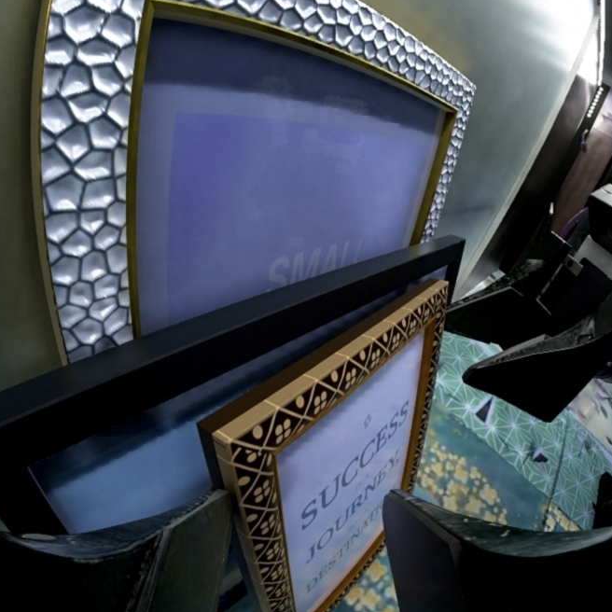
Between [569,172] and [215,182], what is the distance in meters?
1.035

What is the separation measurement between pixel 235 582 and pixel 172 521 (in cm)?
19.6

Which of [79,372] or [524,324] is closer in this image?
[79,372]

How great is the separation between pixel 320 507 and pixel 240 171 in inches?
6.20

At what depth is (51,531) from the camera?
0.080 meters

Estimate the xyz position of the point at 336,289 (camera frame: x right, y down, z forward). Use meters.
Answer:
(0.013, -0.007, 0.155)

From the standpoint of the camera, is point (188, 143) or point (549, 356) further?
point (549, 356)

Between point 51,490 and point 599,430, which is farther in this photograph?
point 599,430

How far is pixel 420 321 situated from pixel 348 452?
0.079 metres

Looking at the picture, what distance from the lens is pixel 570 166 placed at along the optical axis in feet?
2.512

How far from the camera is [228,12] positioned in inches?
2.95

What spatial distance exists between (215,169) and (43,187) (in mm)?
54

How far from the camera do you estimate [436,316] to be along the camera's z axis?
0.222 metres

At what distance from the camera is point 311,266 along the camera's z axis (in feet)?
0.558

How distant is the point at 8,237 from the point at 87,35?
63 millimetres

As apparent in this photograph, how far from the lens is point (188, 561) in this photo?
6.4 cm

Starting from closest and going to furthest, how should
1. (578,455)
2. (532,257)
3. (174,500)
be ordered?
(174,500) → (532,257) → (578,455)

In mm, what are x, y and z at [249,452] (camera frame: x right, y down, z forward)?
(-17, 43, 103)

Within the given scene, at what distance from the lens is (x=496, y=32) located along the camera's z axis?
19.6cm

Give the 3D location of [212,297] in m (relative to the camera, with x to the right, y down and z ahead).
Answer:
(-0.034, -0.003, 0.132)

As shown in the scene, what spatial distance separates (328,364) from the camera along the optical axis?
0.448 ft

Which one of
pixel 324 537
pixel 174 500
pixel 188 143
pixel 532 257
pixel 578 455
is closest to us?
pixel 188 143

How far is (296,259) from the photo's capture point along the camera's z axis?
0.523 feet
